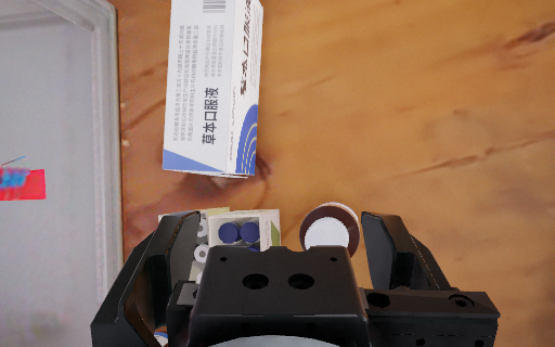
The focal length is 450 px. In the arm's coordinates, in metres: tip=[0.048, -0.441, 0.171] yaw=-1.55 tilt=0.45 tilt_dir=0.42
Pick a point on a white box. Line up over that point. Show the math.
White box: pixel (222, 115)
Spot straight below the gripper: (317, 199)
Error right in the image: about -0.059 m
Error up in the image: about 0.061 m
Image right, in the arm's axes = (cos(yaw), sin(yaw)) = (cos(-1.55), sin(-1.55)) = (0.021, -1.000)
Image up, in the arm's axes = (-sin(yaw), cos(yaw)) = (1.000, 0.021)
Move = error right * image right + error up * image up = -0.059 * (0.021, -1.000) + 0.061 * (1.000, 0.021) = (0.060, 0.060) m
New position = tip + move = (0.048, -0.441) + (0.060, 0.060) = (0.108, -0.381) m
Length of the move = sqrt(0.060^2 + 0.060^2) = 0.085 m
Already lined up (within 0.02 m)? 0.085 >= 0.02, so no
